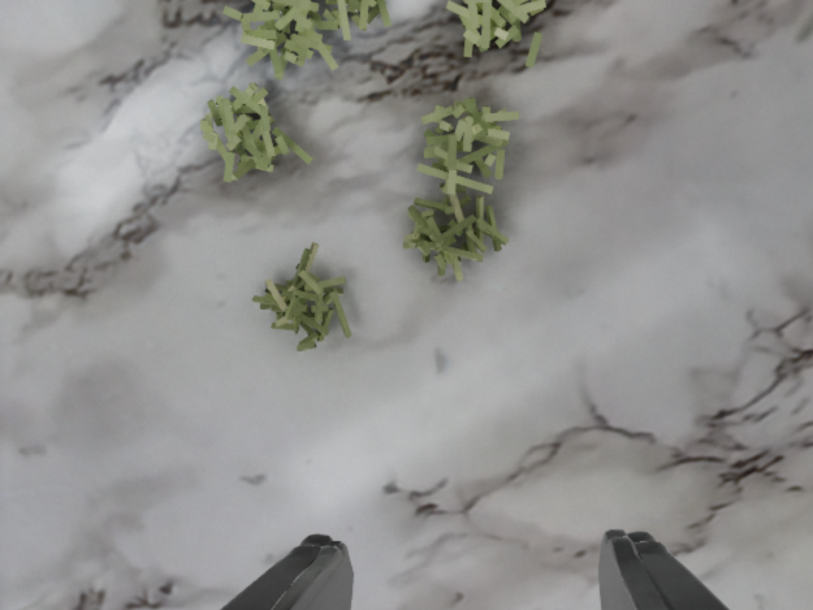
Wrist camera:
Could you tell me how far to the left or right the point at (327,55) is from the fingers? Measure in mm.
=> Best guess: 30 mm left.
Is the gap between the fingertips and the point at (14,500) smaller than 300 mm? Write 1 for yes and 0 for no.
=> 1
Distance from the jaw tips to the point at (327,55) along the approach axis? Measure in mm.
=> Something like 102 mm.
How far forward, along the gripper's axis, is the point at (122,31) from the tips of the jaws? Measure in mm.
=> The point at (122,31): 112 mm.
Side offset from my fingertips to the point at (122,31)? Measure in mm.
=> Maybe 73 mm left.
